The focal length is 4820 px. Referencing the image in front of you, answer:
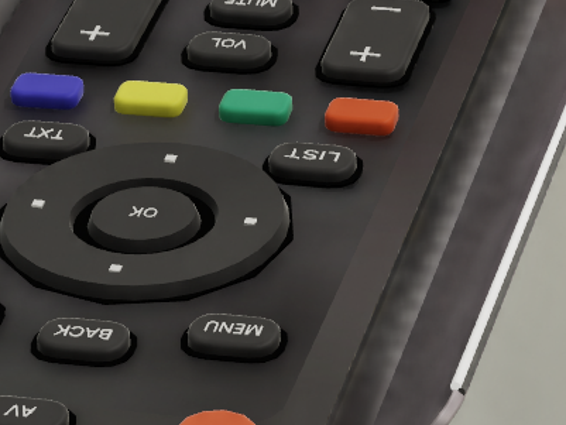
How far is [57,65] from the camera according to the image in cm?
49.1

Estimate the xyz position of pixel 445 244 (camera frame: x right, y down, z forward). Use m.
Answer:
(0.016, 0.003, 0.488)

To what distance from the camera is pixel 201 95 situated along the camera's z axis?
1.587 feet

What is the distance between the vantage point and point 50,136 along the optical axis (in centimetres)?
47.5

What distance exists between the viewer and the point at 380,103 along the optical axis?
1.567 ft

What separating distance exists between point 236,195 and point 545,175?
51mm

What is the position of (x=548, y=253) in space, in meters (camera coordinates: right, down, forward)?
(0.056, 0.009, 1.019)

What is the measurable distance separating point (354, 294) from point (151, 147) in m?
0.033

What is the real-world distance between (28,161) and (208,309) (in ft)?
0.112

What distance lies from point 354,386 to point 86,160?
0.045 metres

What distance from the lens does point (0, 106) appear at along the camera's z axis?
19.07 inches

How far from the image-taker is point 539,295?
1015 millimetres

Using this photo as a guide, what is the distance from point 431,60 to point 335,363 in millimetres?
59

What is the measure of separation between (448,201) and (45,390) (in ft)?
0.193

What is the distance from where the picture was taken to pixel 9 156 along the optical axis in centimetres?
47.4

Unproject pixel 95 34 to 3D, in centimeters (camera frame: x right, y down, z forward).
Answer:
(-1.9, -1.8, 49.2)

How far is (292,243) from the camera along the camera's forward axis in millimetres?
458

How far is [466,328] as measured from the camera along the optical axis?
0.481 m
